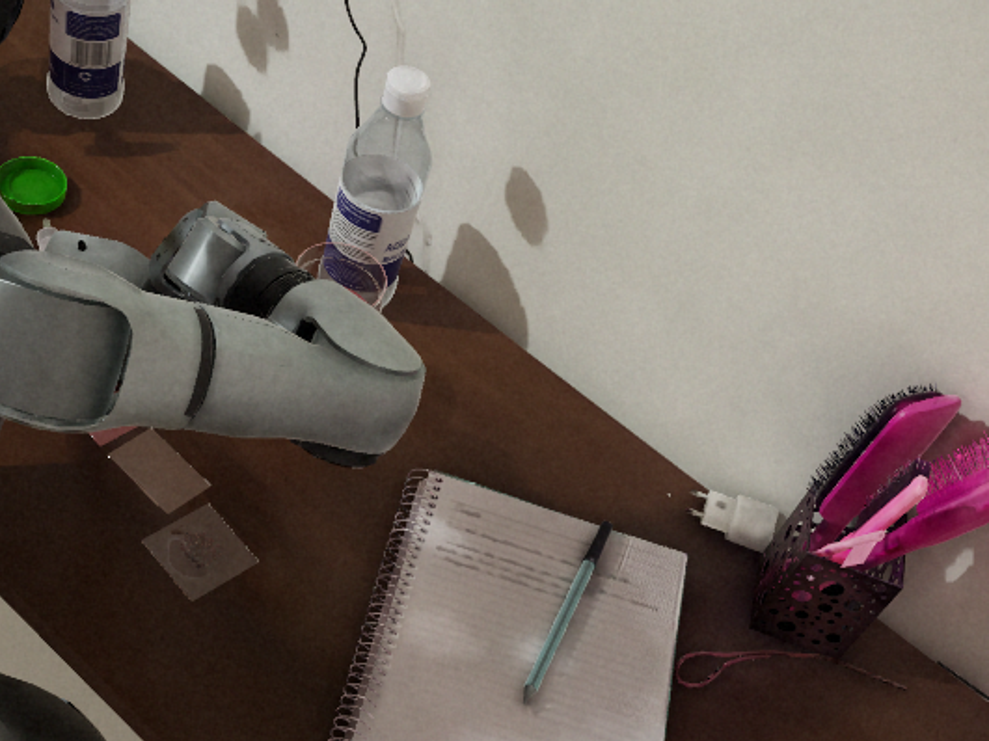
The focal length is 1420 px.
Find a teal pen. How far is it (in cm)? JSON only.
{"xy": [541, 663], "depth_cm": 96.7}
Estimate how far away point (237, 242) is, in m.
0.86
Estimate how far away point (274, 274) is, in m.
0.84
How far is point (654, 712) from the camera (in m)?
0.97
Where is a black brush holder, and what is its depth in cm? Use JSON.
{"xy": [816, 624], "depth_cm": 103.4}
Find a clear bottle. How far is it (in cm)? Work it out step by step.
Pixel: (84, 75)
Edges: (50, 56), (124, 60)
Span in the image = √((124 − 50)² + (60 − 56)²) = 74 px
Actual span ≈ 6.2 cm
Depth = focal length × actual span ÷ span in the image = 1420 × 6.2 ÷ 74 = 119.0 cm
